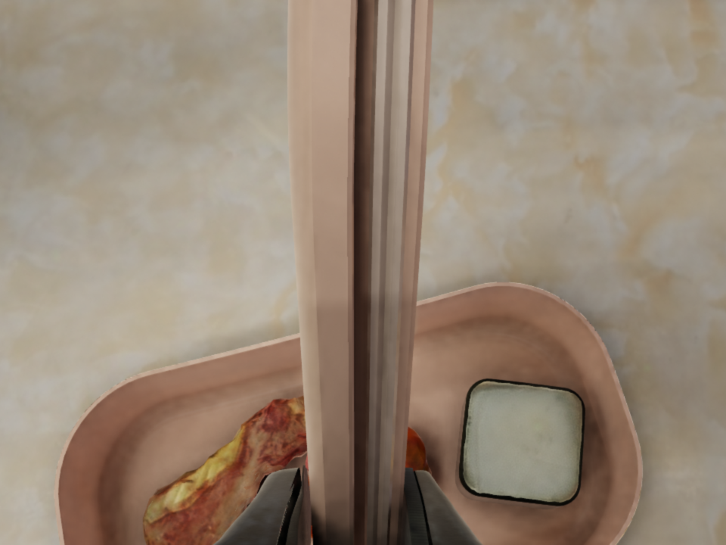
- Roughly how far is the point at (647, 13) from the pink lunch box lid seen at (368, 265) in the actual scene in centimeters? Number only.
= 35
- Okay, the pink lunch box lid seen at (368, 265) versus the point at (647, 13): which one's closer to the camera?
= pink lunch box lid seen at (368, 265)
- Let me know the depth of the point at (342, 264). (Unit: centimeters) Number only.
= 9
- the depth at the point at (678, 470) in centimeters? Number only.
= 34
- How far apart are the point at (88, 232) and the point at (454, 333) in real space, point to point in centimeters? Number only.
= 15
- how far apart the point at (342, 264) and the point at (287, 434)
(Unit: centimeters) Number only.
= 25
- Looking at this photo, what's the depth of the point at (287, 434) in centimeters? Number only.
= 33
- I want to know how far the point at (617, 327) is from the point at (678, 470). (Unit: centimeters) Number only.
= 6
